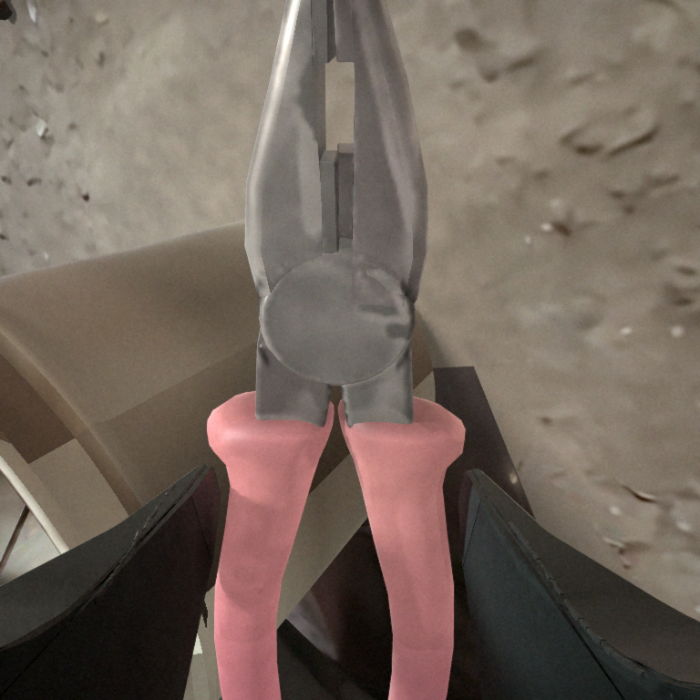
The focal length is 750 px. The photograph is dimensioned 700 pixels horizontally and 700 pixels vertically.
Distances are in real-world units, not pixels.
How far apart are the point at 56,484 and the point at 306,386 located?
0.544 ft

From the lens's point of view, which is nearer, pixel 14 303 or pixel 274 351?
pixel 274 351

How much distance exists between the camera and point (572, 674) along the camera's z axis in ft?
0.26

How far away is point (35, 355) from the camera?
276mm

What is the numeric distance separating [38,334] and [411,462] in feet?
0.70

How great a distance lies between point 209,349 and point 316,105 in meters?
0.23

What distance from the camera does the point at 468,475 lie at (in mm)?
140

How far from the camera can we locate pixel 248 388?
1.083ft

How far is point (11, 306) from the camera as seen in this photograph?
0.996ft

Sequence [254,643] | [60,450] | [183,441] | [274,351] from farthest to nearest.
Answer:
[183,441], [60,450], [254,643], [274,351]

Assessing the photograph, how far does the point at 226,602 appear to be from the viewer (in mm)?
146

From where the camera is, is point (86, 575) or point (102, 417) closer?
point (86, 575)

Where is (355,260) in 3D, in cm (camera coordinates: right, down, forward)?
(0.1, -1.4, 11.4)

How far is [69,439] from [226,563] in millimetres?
146

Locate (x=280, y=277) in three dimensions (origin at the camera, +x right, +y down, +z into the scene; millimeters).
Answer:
(-11, -11, 115)

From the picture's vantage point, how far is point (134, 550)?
0.329 ft

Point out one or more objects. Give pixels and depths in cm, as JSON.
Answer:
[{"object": "pink handled pliers", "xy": [305, 264], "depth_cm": 11.4}]

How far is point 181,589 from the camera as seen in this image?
0.12 m
